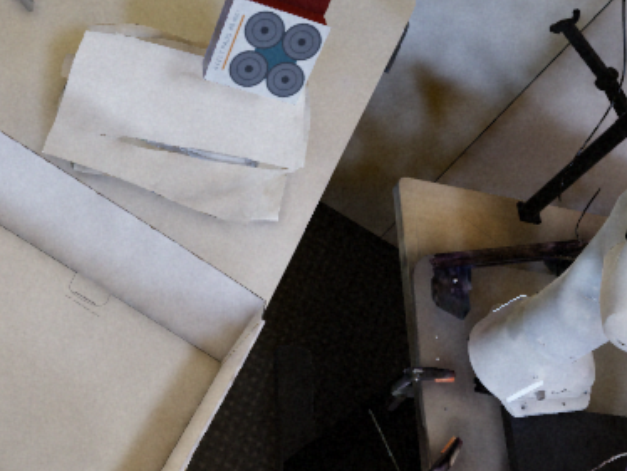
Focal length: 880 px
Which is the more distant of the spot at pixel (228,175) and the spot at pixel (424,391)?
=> The spot at pixel (424,391)
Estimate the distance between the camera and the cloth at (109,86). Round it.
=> 112 centimetres
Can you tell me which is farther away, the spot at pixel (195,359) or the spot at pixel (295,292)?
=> The spot at pixel (295,292)
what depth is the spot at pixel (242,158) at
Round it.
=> 122 centimetres
